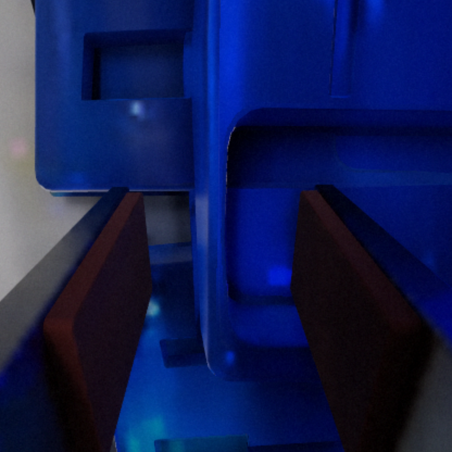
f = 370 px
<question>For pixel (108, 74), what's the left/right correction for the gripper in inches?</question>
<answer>Close to 1.2 in left.</answer>
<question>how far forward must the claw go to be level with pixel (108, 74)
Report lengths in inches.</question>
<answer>1.5 in forward.</answer>
